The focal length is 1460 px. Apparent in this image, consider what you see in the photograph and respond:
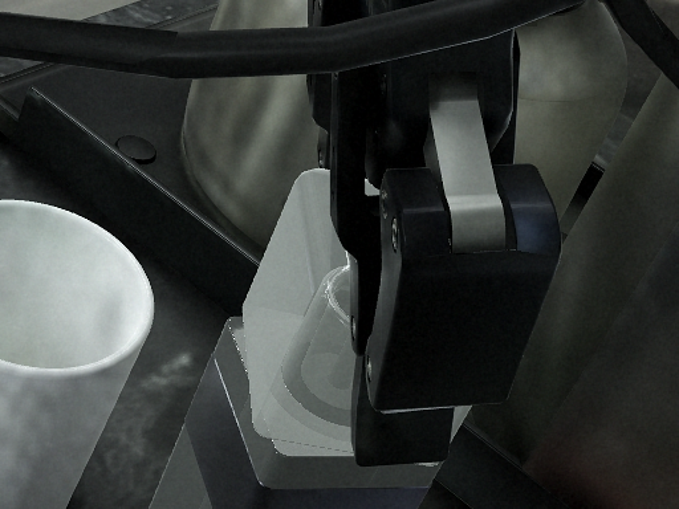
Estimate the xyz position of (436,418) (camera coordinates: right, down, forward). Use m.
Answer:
(0.022, 0.036, 0.325)

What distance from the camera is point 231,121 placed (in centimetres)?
56.6

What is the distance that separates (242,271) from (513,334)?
0.287 meters

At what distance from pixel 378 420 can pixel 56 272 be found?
164mm

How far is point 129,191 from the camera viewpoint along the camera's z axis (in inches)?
22.10

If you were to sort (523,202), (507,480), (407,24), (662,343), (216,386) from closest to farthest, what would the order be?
(407,24) < (523,202) < (216,386) < (662,343) < (507,480)

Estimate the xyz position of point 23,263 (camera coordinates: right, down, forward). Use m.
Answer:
(-0.097, 0.003, 0.450)

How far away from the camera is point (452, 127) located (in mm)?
254

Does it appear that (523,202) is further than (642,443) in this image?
No

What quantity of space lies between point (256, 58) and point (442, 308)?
0.113 metres

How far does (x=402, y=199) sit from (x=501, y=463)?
0.907ft

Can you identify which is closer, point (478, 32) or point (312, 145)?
point (478, 32)

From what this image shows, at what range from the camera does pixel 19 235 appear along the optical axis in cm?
44.3

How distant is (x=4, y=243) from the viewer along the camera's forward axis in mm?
443

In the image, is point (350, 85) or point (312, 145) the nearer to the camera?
point (350, 85)

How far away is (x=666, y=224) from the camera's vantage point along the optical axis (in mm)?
442

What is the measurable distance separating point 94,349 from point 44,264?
1.20 inches

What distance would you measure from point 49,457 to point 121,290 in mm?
55

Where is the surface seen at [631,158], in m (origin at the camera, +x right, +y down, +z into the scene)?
(0.094, -0.031, 0.469)

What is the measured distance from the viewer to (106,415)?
42.8cm

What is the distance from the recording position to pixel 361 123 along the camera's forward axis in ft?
0.917

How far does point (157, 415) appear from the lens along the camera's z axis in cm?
50.9

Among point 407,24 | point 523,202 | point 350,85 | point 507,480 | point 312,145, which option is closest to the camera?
point 407,24
